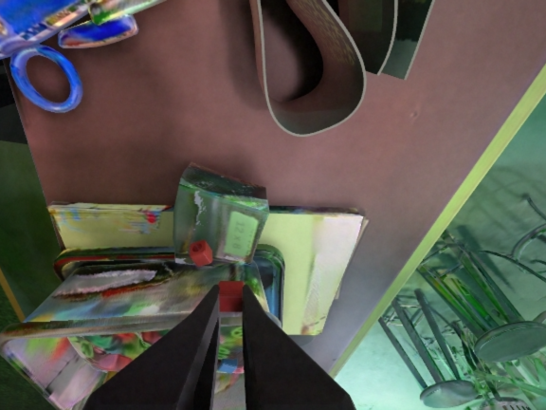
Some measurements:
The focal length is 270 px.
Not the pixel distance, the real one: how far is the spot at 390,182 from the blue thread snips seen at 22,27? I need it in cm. 22.1 cm
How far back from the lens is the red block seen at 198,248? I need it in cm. 16.3 cm
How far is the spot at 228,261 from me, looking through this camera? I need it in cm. 18.3 cm
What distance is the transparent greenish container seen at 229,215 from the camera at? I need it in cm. 15.8 cm
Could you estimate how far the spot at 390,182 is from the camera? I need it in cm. 19.3 cm
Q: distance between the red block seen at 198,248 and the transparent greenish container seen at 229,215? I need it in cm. 3.0 cm
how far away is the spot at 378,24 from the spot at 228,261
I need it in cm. 14.9 cm
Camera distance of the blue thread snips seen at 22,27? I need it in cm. 10.7 cm
